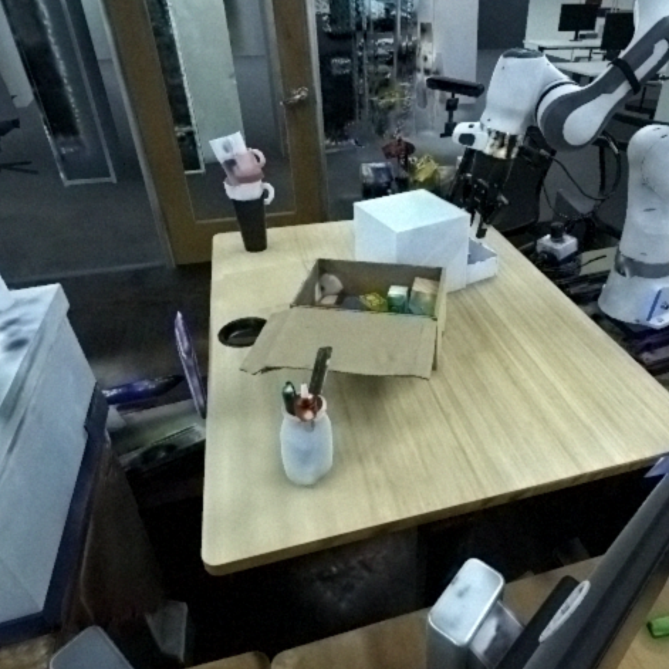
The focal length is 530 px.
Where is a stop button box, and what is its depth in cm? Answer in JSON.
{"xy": [548, 247], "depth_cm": 140.1}
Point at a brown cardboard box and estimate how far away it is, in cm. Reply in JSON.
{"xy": [401, 341], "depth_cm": 75.4}
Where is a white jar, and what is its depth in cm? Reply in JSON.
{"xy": [301, 456], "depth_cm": 64.0}
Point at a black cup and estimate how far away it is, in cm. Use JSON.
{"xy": [250, 236], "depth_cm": 119.0}
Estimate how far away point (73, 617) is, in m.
0.82
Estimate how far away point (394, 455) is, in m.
0.71
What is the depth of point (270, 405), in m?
0.79
